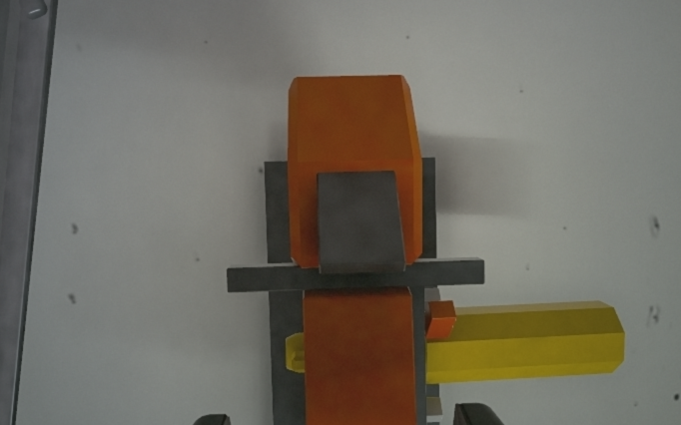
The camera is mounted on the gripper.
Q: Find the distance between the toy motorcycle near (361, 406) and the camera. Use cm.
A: About 11.7cm
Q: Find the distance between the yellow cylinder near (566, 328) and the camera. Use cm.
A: About 15.1cm
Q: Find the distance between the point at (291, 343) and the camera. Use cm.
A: About 15.0cm
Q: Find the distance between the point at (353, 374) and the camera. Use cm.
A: About 11.8cm
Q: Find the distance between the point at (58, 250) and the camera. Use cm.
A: About 19.8cm
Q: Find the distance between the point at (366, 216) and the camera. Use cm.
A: About 10.6cm
